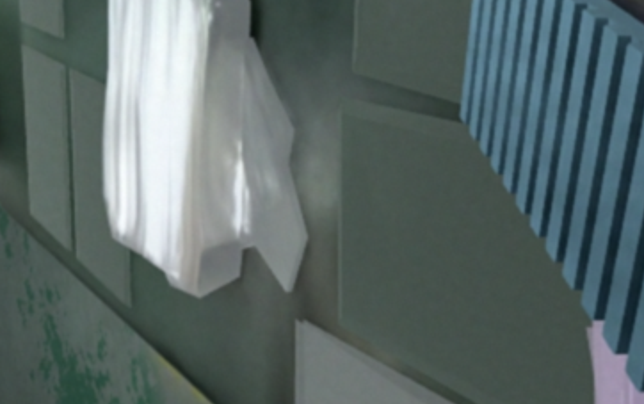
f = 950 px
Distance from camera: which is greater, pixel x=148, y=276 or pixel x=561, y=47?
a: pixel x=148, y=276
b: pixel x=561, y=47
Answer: a: pixel x=148, y=276
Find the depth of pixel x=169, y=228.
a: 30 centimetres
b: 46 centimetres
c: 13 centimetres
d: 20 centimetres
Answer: a: 30 centimetres
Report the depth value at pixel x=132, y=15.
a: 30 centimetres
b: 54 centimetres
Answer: a: 30 centimetres
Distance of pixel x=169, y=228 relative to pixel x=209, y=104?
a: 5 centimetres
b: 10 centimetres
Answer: a: 5 centimetres
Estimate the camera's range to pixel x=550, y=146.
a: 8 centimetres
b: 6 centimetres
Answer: a: 8 centimetres
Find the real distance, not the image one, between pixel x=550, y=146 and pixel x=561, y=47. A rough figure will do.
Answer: 1 centimetre
